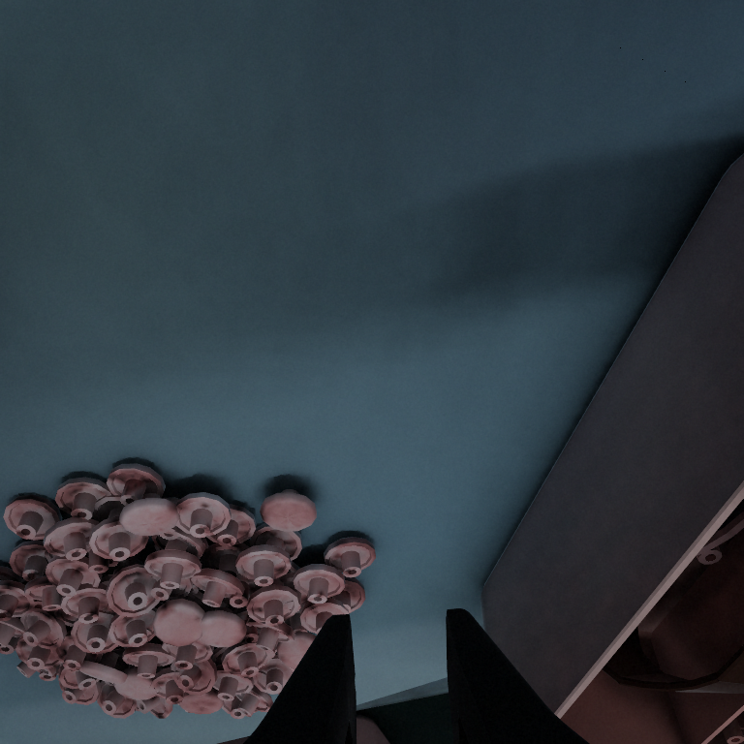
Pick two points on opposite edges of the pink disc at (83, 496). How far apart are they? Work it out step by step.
Actual size: about 1.1 cm
Edges: (65, 481), (94, 506)
Size in the image = sqrt((94 - 65)^2 + (506 - 481)^2) = 38 px
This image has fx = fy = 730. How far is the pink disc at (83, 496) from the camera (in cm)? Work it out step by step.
Depth = focal length * actual size / size in the image = 730 * 1.1 / 38 = 21.1 cm
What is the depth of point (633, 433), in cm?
16.2
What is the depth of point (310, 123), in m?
0.147
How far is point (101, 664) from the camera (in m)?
0.231
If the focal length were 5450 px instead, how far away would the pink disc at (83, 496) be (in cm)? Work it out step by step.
Depth = focal length * actual size / size in the image = 5450 * 1.1 / 38 = 157.8 cm
